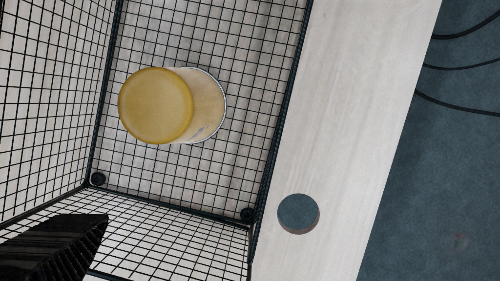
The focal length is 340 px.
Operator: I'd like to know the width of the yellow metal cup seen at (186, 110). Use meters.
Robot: 0.061 m
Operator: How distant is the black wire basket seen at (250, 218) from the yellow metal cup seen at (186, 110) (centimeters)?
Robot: 17.6 cm
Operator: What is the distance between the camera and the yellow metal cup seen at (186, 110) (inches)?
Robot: 10.3 in
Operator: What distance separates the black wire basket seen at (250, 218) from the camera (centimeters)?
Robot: 38.6 cm
